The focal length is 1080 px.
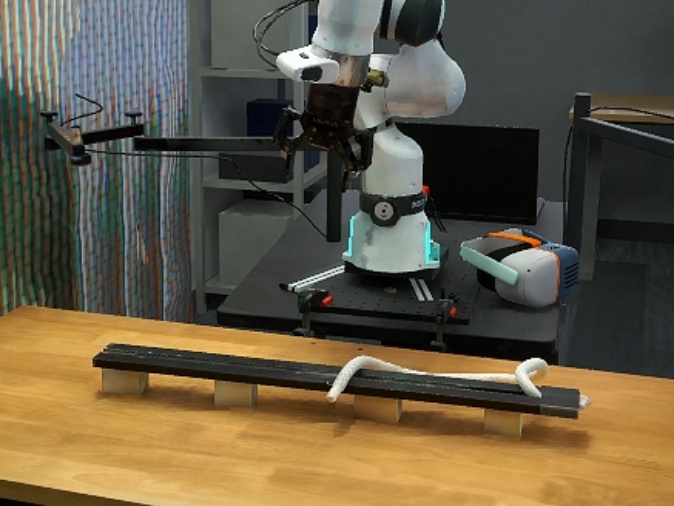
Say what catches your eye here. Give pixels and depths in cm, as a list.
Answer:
- headset (512,278): 193.5 cm

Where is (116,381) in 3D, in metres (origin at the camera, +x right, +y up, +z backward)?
(-0.317, -0.185, -1.550)

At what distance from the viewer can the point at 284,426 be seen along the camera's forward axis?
145.8 cm

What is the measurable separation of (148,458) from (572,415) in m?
0.540

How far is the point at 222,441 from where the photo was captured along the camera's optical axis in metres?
1.408

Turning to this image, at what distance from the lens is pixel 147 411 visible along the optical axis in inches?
59.04

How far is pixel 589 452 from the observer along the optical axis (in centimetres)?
139.6

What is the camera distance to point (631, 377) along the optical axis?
5.412ft

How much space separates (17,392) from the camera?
1556 mm

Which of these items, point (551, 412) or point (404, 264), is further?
point (404, 264)

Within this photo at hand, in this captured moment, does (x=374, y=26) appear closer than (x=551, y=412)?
No

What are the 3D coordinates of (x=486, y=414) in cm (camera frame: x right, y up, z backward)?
(19.6, -21.1, -143.4)

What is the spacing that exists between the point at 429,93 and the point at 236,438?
759 millimetres

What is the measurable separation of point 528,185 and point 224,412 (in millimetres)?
1257

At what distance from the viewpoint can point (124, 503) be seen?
4.114 ft

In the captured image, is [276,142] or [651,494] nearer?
[651,494]

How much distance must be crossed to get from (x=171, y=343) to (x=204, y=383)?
0.186 meters

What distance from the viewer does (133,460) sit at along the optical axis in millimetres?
1352
